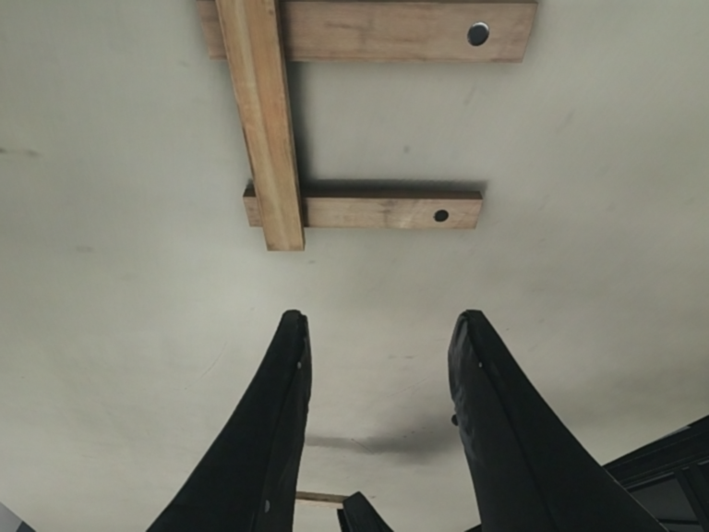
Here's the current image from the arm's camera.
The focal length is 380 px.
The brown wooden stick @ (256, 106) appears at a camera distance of 13.8 cm.
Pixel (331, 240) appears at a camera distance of 20.1 cm.
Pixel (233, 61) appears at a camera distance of 12.8 cm.
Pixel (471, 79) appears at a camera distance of 14.5 cm.
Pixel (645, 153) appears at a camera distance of 16.5 cm.
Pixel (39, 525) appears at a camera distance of 63.7 cm.
